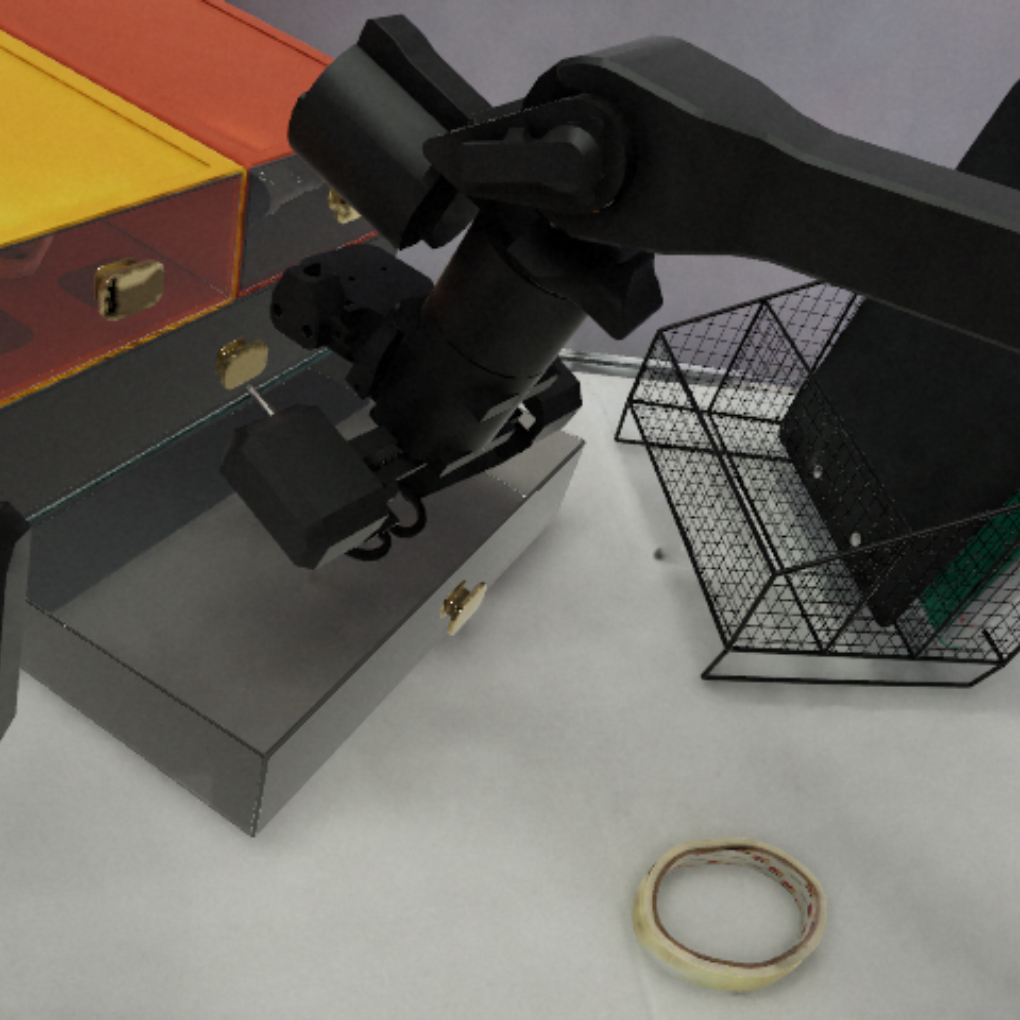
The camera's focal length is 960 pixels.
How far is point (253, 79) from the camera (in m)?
0.556
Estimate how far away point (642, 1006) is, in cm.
46.9
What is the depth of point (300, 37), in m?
0.706
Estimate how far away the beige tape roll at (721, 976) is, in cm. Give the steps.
Real size ≈ 10.3 cm
Edges: (635, 894), (824, 932)
Size in the image = √((824 - 635)² + (932 - 894)²) = 193 px
Distance from the camera = focal length × real size / size in the image = 960 × 10.3 / 193 = 51.2 cm
